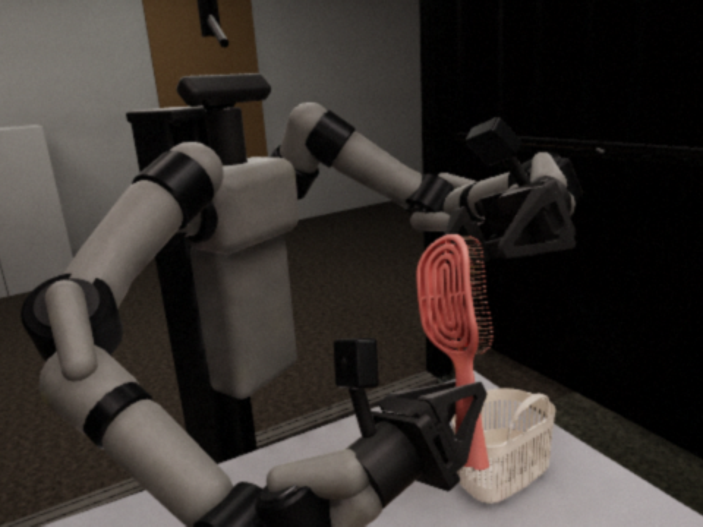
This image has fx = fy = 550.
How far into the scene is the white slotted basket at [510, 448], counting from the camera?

approximately 751 mm

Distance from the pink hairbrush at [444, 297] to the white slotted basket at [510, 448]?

approximately 331 mm

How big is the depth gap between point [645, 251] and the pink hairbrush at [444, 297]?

approximately 1218 mm

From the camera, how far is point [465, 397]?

approximately 503 mm

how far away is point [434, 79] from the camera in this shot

approximately 1966 mm

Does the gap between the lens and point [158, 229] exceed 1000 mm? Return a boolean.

false

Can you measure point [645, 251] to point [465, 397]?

approximately 1507 mm

